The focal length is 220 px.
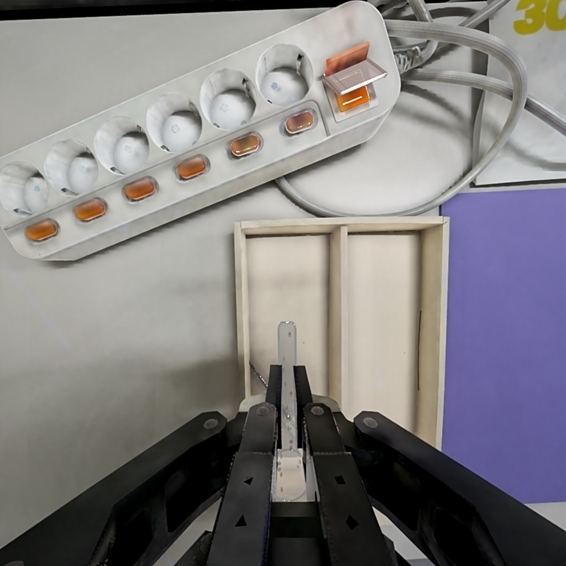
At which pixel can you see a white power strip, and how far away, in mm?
[278,89], 165 mm

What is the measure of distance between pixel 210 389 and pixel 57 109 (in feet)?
0.953

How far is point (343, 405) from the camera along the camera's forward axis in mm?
192

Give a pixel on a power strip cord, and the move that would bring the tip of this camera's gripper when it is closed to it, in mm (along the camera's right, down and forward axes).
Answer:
(517, 94), offset (169, -197, 28)

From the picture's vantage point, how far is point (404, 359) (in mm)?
215

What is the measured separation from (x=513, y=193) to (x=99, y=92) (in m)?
0.387

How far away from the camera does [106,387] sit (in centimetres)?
21.4

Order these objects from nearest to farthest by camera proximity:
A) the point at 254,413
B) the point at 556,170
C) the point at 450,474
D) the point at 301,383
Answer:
the point at 450,474 < the point at 254,413 < the point at 301,383 < the point at 556,170

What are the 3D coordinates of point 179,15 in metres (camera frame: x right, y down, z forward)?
(-0.089, -0.231, 0.186)

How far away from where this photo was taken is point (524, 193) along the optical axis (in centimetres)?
20.2

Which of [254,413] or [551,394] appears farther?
[551,394]

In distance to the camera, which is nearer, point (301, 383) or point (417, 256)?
point (301, 383)

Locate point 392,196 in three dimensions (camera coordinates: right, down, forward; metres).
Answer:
(0.103, -0.081, 0.202)

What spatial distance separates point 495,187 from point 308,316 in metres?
0.214

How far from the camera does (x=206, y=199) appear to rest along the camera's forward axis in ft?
0.583

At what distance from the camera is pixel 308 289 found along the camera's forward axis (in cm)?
20.7

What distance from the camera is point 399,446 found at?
0.069 m

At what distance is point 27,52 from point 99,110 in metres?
0.074

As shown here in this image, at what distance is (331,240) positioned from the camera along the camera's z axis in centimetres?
19.8
